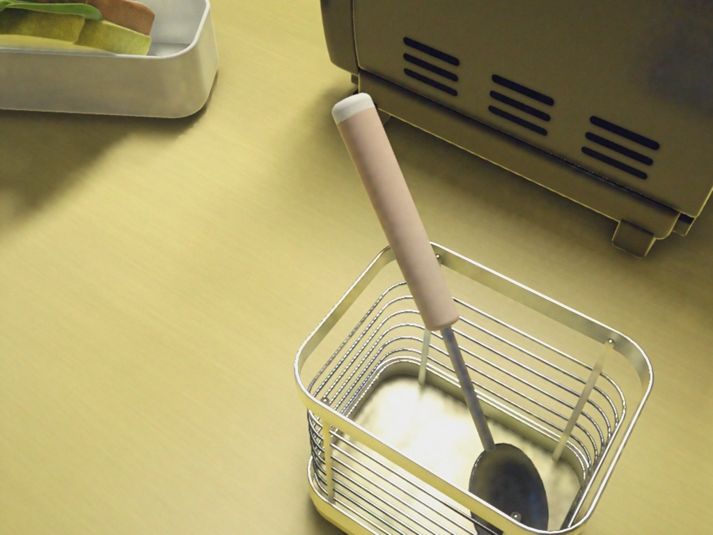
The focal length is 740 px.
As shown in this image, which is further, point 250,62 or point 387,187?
point 250,62

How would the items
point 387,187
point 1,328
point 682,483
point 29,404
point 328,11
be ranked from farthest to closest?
point 328,11
point 1,328
point 29,404
point 682,483
point 387,187

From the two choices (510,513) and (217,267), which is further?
(217,267)

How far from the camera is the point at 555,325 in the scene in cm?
36.7

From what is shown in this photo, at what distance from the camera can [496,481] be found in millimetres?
269

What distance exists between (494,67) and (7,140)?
0.295 metres

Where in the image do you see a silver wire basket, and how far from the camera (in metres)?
[429, 453], 0.314 metres

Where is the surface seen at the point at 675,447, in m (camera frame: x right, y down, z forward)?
(0.140, 0.079, 0.326)

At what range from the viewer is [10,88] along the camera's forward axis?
1.482 ft

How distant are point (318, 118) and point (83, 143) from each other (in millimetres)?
145

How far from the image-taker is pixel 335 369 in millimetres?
269

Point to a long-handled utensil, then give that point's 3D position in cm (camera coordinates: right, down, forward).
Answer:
[376,165], at (0.7, -3.4, 25.1)

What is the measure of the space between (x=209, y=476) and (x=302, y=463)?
0.040 m

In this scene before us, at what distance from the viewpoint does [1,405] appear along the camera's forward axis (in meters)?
0.340

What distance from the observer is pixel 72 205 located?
41.9 cm

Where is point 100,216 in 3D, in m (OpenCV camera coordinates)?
(-0.143, -0.029, 0.414)

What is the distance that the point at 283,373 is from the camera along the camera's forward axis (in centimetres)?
35.1

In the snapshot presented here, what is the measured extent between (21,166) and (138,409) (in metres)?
0.189

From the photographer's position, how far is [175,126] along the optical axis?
462 mm
